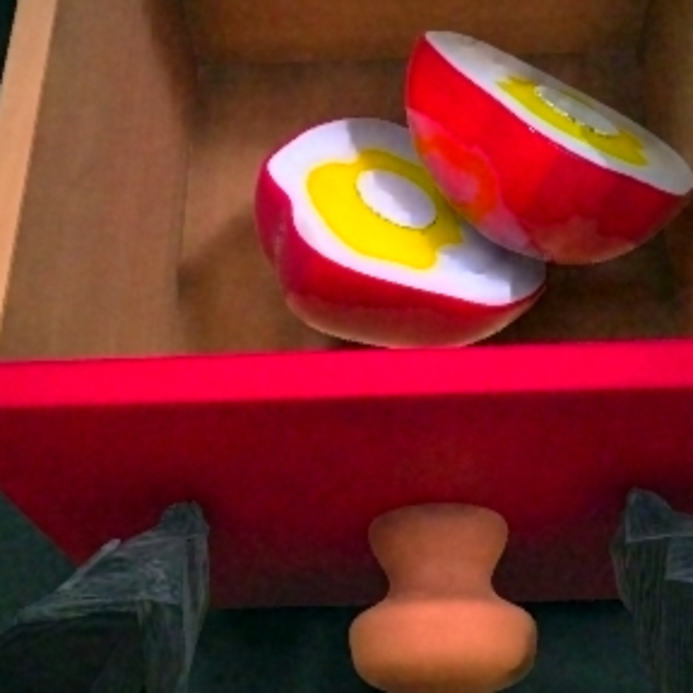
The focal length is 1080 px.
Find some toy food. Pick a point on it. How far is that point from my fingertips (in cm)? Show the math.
Where the fingertips would meet: at (410, 518), depth ≈ 14.1 cm
Toy food: at (482, 116), depth ≈ 17.3 cm
Ahead = object depth - fingertip depth = 17.3 - 14.1 = 3.2 cm
Right of the fingertips ≈ 1.3 cm
Down from the fingertips ≈ -5.9 cm
Total distance = sqrt(ahead^2 + right^2 + down^2) = sqrt(3.2^2 + 1.3^2 + (-5.9)^2) = 6.8 cm
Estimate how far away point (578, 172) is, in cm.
16.6
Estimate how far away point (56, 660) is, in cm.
10.0
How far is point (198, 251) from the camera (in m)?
0.223
